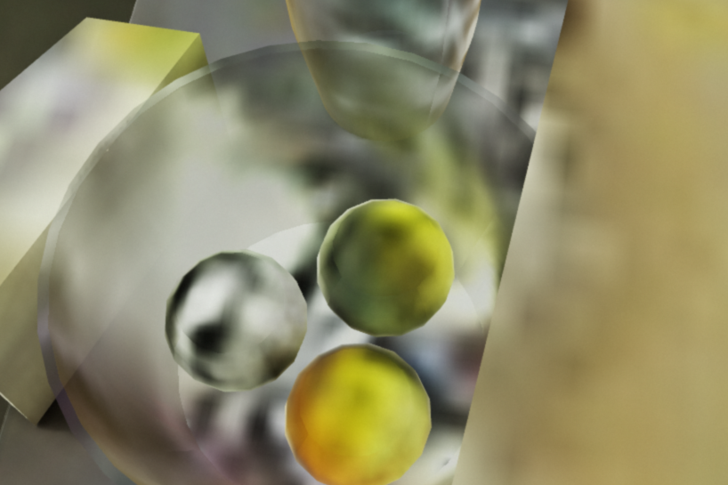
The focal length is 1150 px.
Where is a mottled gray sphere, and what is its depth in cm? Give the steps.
Pixel: (238, 328)
Opposite edges: (165, 320), (307, 320)
Apparent size = 307 − 165 = 142 px
Actual size ≈ 4.0 cm
Depth = focal length × actual size ÷ apparent size = 1150 × 4.0 ÷ 142 = 32.4 cm
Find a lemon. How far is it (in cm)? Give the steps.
Pixel: (349, 424)
Opposite edges: (305, 469), (409, 365)
Apparent size = √((409 − 305)² + (469 − 365)²) = 147 px
Actual size ≈ 4.0 cm
Depth = focal length × actual size ÷ apparent size = 1150 × 4.0 ÷ 147 = 31.3 cm
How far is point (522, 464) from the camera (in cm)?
22.3
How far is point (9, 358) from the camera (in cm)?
31.0
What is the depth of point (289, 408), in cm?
31.7
